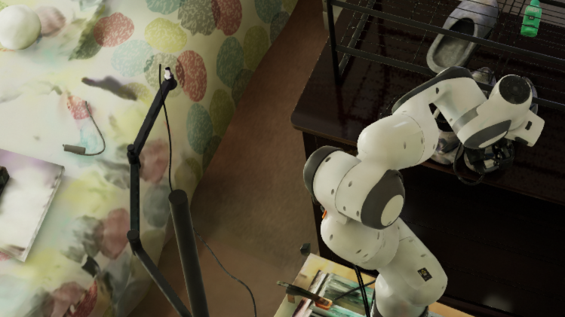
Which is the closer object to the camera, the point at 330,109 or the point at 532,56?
the point at 532,56

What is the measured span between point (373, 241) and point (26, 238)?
4.468 feet

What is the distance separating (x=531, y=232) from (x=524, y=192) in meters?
0.204

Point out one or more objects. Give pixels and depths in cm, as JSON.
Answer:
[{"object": "dark brown furniture", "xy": [454, 217], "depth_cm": 491.2}, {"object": "black metal shoe rack", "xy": [370, 4], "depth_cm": 496.4}]

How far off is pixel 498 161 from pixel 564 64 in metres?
0.332

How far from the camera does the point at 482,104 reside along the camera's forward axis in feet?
13.625

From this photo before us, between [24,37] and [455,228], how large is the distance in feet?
4.255

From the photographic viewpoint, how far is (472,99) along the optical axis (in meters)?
4.159

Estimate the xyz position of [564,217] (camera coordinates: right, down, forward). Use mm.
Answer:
(669, 141, 4722)

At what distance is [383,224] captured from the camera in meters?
3.880

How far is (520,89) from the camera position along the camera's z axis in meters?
4.140

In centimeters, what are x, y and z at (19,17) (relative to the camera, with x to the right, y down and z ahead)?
(-70.5, -37.9, 535.5)

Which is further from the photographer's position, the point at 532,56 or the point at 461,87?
the point at 532,56

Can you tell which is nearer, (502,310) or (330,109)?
(330,109)

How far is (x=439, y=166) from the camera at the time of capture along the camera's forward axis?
4.714 meters

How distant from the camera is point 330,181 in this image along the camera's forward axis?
3.900 m

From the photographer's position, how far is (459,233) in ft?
16.293

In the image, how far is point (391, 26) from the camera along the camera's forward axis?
495.8 centimetres
